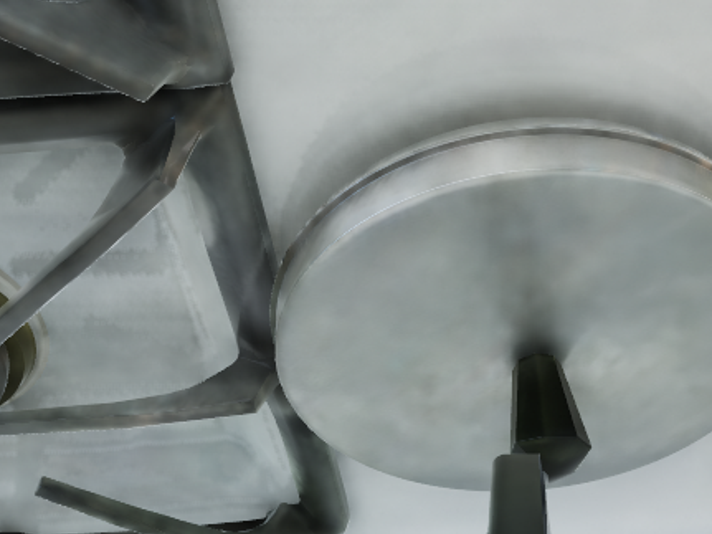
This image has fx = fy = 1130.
<question>Operator question: how far should I jog the arm left/right and up/down to center on the grate seen at (159, 126) in inches?</question>
<answer>The offset is 4.8 inches to the left and 1.6 inches up.</answer>
<question>Looking at this frame, how far are the fingertips from the silver pot lid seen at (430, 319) in inches?</question>
<answer>About 6.3 inches from the silver pot lid.</answer>
<question>left shift needed to align gripper with the point at (164, 63)? Return a boolean.</question>
<answer>True</answer>
<question>what's the in-plane offset to the point at (398, 71) from the tool tip's line
Give it in inches.</question>
<answer>The move is 2.3 inches to the left and 2.2 inches up.</answer>
<question>Would the jaws have to travel up or down in the wrist-cam image to be aimed directly at the point at (164, 63)?</question>
<answer>Up, as the camera sees it.</answer>
<question>would 3 inches of forward travel leave the gripper short of the grate seen at (159, 126)
Return a boolean.</question>
<answer>True</answer>
<question>remaining end effector advance to the point at (164, 63) in inches?</question>
<answer>About 4.7 inches.</answer>
<question>how far till the fingertips are even with the point at (398, 71)
Give it in inches.</question>
<answer>About 5.5 inches.</answer>
